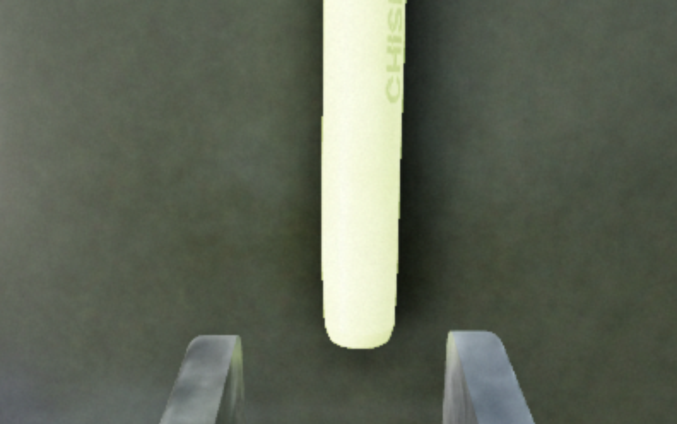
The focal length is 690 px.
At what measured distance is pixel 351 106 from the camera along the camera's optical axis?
114mm

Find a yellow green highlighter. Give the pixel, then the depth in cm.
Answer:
(361, 194), 11.6 cm

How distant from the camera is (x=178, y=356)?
0.136 meters

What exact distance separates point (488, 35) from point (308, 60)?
1.30 inches

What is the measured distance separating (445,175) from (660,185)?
40mm

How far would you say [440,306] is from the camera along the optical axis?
133mm

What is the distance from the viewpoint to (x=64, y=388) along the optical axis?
0.138 meters

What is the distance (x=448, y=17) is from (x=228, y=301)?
6.8 cm

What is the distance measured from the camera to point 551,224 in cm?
13.0

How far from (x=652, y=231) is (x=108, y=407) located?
0.365 ft

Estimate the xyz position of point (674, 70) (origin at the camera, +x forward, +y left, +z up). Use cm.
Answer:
(12.5, -6.1, 2.6)

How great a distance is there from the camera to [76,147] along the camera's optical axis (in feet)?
0.423

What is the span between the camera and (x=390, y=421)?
0.138 meters

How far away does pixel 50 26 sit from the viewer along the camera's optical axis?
0.410 feet

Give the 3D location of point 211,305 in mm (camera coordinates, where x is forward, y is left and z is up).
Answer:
(134, 25, -18)
